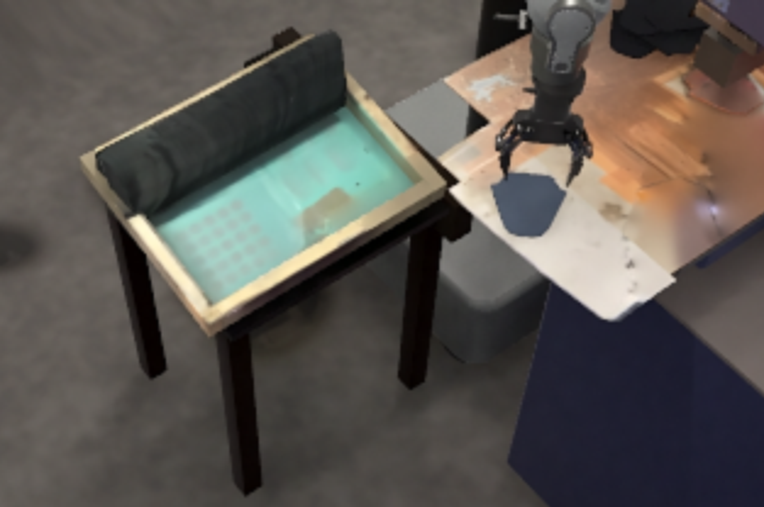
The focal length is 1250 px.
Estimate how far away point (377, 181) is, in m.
2.17
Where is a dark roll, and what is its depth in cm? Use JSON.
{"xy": [120, 164], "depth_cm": 204.6}
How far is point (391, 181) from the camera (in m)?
2.17
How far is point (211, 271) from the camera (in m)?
2.08
